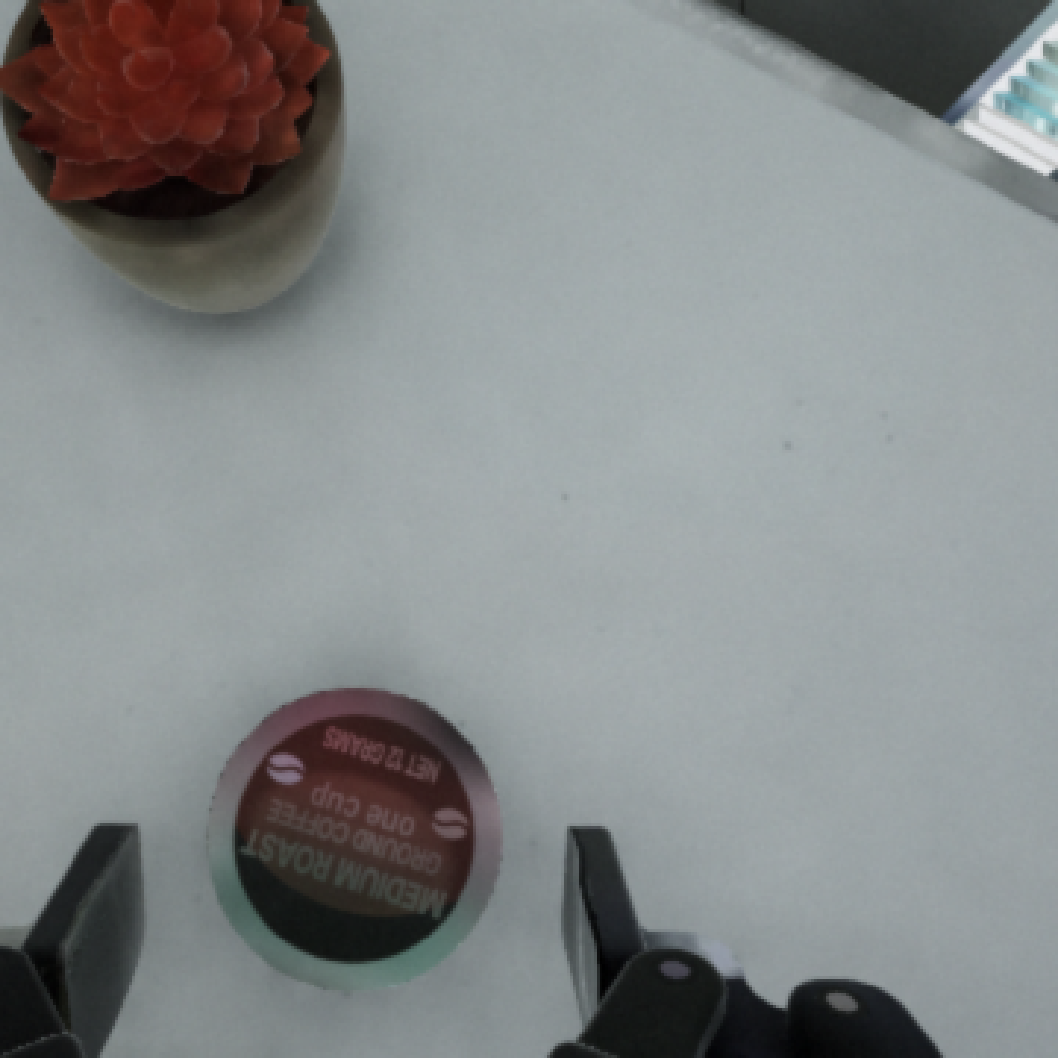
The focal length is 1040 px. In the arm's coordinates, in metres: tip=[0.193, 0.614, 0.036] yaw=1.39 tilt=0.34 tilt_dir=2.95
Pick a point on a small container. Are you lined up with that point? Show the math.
Small container: at (177, 174)
Going straight down, the gripper lands at: (368, 821)
Offset right in the image: about -0.031 m
Offset up in the image: about 0.116 m
Image right, in the arm's axes = (cos(yaw), sin(yaw)) = (cos(1.39), sin(1.39)) = (0.180, 0.984)
Image up, in the arm's axes = (-sin(yaw), cos(yaw)) = (-0.984, 0.180)
Move = offset right * image right + offset up * image up = -0.031 * (0.180, 0.984) + 0.116 * (-0.984, 0.180) = (-0.120, -0.010) m
New position = tip + move = (0.193, 0.614) + (-0.120, -0.010) = (0.073, 0.604) m
Distance to move = sqrt((-0.120)^2 + (-0.010)^2) = 0.120 m
Lined up (within 0.02 m)? 0.120 >= 0.02, so no
